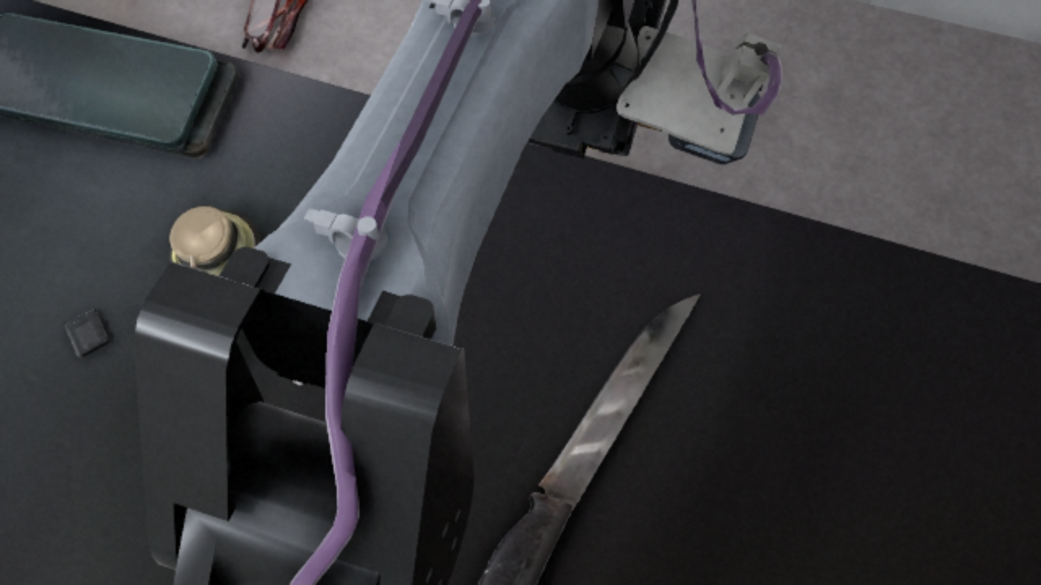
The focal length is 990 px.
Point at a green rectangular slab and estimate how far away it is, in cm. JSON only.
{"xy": [153, 72], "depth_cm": 70.6}
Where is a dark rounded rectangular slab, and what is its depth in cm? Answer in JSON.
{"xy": [226, 73], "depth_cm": 71.4}
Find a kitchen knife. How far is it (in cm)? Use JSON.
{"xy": [631, 379], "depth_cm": 61.8}
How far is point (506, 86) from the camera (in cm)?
33.5
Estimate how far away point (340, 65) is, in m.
0.726
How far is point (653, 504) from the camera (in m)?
0.592
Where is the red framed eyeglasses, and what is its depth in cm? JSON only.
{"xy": [259, 23], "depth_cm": 71.8}
